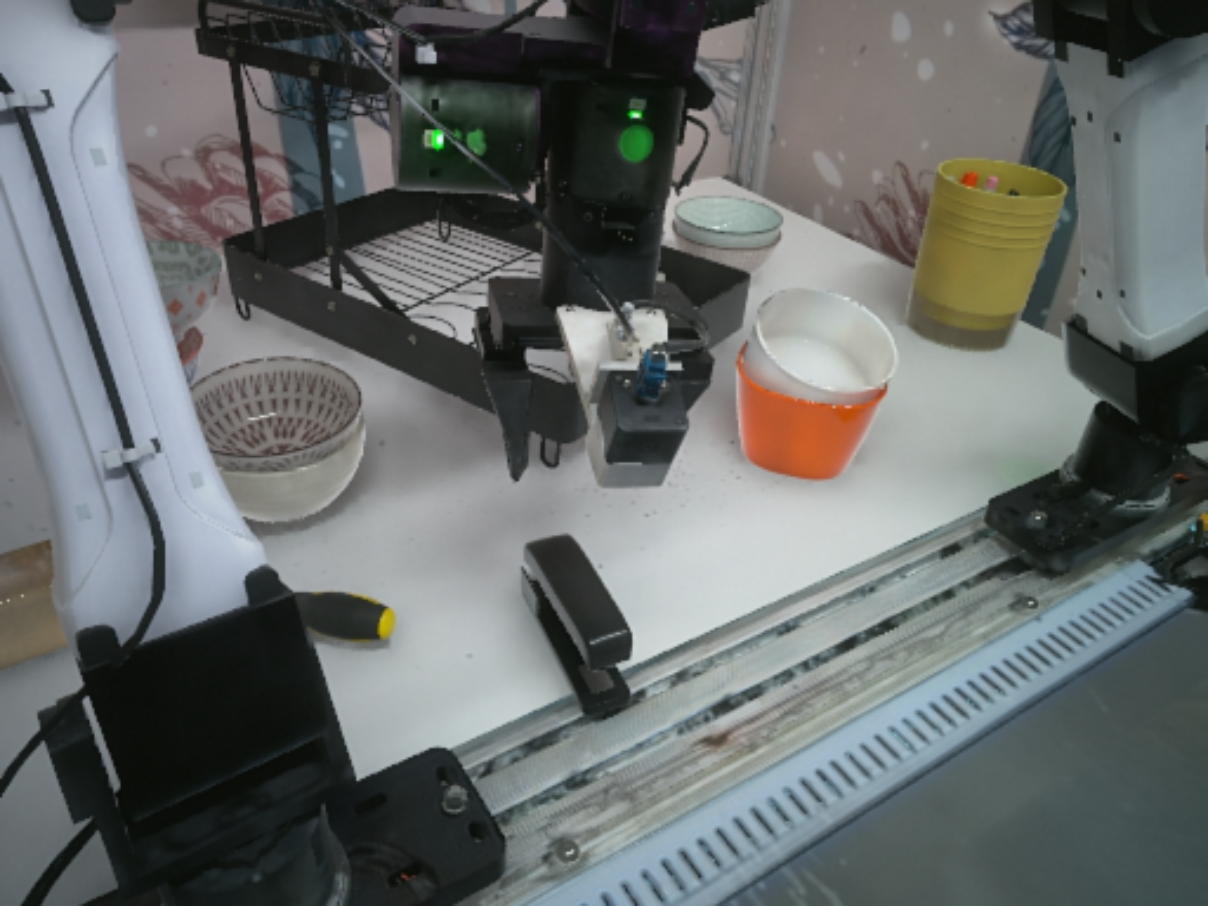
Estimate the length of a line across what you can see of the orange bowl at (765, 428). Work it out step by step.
Actual size ~ 9.7 cm
Endpoints: (736, 399), (865, 438)
Size in pixels = sqrt((865 - 736)**2 + (438 - 399)**2) = 135 px
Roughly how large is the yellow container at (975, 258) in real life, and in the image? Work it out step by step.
Actual size ~ 18.8 cm
Endpoints: (962, 350), (1005, 162)
Size in pixels = sqrt((1005 - 962)**2 + (350 - 162)**2) = 193 px
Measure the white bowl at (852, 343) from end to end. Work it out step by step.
Actual size ~ 10.6 cm
Endpoints: (754, 325), (895, 372)
Size in pixels = sqrt((895 - 754)**2 + (372 - 325)**2) = 149 px
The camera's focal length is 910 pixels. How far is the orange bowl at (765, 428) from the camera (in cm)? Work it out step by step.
Distance = focal length * actual size / size in pixels = 910 * 9.7 / 135 = 65.4 cm
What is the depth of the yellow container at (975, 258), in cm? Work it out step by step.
Distance = focal length * actual size / size in pixels = 910 * 18.8 / 193 = 88.6 cm
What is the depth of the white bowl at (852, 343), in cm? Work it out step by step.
Distance = focal length * actual size / size in pixels = 910 * 10.6 / 149 = 64.7 cm
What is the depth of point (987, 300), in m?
0.852
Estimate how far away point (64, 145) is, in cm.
26.3
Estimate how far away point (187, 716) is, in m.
0.298
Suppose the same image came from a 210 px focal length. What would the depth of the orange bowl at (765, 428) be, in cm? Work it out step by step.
Distance = focal length * actual size / size in pixels = 210 * 9.7 / 135 = 15.1 cm
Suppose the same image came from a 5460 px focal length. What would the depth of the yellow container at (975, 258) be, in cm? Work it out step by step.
Distance = focal length * actual size / size in pixels = 5460 * 18.8 / 193 = 531.9 cm
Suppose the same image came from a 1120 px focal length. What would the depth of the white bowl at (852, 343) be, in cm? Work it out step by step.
Distance = focal length * actual size / size in pixels = 1120 * 10.6 / 149 = 79.7 cm
